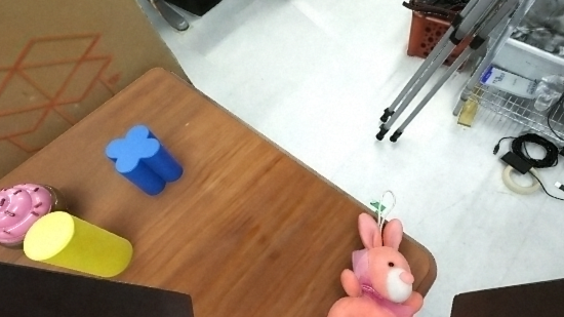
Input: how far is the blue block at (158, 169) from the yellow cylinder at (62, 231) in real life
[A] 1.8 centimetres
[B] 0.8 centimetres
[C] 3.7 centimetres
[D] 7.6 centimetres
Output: D
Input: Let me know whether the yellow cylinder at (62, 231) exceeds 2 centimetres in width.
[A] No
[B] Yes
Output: B
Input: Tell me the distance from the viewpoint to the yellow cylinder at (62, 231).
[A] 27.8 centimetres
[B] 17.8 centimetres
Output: B
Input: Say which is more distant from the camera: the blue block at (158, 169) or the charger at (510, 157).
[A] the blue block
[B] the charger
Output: B
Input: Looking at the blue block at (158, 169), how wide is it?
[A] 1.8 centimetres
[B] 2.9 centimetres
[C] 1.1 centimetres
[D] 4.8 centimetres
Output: D
